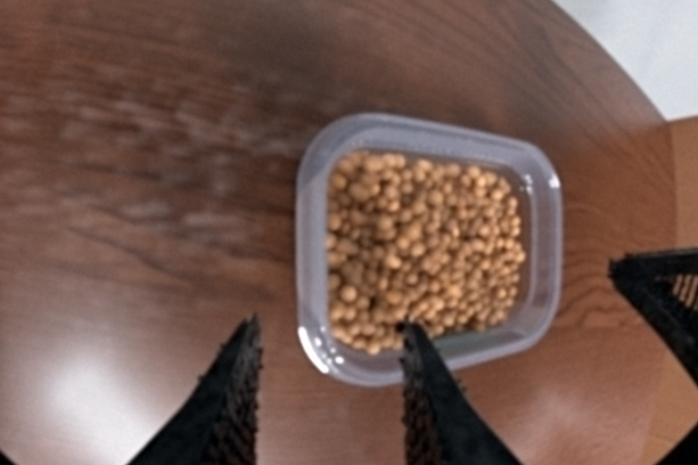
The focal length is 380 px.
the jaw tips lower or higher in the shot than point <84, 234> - Lower.
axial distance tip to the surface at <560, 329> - 10.9 cm.
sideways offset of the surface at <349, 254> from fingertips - Right 0.6 cm.
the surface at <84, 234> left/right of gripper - Left.
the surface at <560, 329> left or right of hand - Right.
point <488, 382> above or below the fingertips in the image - Below.
